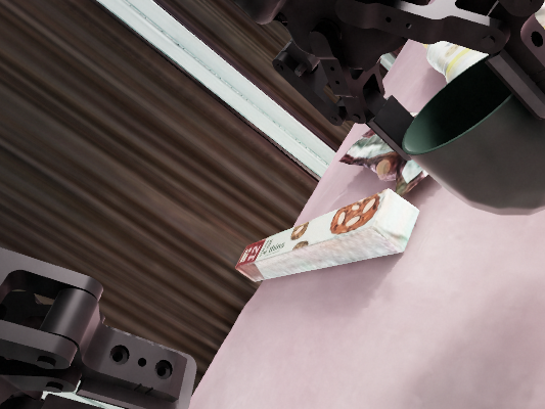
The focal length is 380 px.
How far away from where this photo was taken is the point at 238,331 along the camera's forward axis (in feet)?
1.788

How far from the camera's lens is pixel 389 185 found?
0.445m

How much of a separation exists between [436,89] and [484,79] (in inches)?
11.43

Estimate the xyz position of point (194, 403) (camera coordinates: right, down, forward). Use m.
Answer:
(-0.106, 0.271, 0.521)

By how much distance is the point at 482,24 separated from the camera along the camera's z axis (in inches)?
5.76

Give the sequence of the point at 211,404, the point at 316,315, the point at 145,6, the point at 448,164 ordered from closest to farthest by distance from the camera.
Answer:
the point at 448,164
the point at 316,315
the point at 211,404
the point at 145,6

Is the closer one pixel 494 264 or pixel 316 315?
pixel 494 264

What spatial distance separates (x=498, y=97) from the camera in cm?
22.9

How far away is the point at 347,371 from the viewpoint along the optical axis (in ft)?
1.035

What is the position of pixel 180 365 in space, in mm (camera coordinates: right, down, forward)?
(-33, 58, 137)

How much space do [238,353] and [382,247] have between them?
0.848 ft

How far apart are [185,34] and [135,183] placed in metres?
0.261

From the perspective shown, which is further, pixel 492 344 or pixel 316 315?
pixel 316 315

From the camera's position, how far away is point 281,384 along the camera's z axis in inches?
14.95

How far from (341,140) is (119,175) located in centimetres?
41.5

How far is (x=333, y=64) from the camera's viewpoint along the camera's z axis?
202 mm

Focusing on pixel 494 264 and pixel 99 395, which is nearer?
pixel 99 395

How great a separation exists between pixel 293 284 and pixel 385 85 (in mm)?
390

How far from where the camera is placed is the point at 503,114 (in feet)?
0.554

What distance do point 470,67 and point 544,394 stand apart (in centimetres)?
17.7

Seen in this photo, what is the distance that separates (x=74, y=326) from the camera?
106 mm

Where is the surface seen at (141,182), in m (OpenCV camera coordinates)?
(-0.211, -0.035, 0.614)

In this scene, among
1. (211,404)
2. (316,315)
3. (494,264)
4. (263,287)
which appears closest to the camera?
(494,264)
